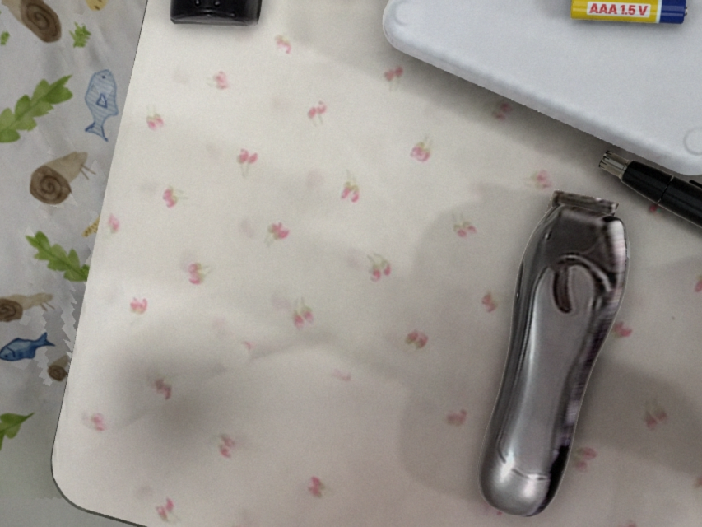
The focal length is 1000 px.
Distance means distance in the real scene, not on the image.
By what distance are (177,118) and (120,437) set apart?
15.2cm

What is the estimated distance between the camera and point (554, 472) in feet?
1.292

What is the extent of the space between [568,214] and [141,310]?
20.0 centimetres

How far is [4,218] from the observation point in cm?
92.5

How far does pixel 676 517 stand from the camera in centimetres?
40.5

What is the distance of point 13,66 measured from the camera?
2.937ft

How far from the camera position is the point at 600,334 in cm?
39.3

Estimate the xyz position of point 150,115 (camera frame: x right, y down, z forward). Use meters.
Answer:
(-0.096, -0.071, 0.478)

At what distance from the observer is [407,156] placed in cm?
44.9

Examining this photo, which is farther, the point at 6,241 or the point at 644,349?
the point at 6,241

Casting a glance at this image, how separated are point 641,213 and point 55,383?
73.2 centimetres

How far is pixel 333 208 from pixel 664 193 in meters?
0.143

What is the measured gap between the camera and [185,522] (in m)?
0.450

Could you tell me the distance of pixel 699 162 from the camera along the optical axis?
38.9cm

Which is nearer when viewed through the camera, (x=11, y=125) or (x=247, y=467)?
(x=247, y=467)

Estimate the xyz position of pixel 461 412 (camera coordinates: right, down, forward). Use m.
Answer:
(0.047, 0.064, 0.429)

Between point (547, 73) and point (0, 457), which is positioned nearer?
point (547, 73)
